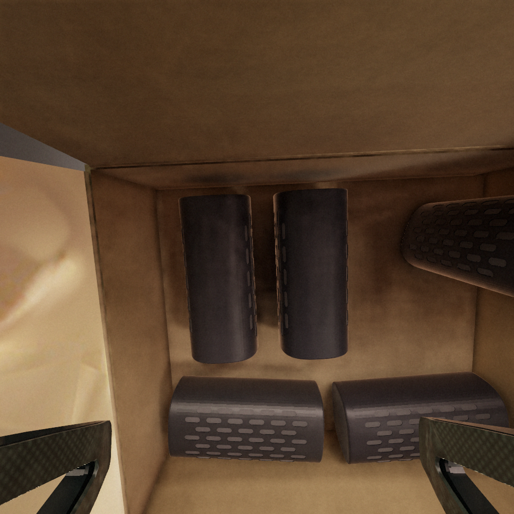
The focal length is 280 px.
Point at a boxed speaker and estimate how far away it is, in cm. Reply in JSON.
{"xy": [229, 264], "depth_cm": 32.9}
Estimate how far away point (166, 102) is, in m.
0.155
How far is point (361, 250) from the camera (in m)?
0.419
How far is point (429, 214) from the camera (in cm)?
36.7
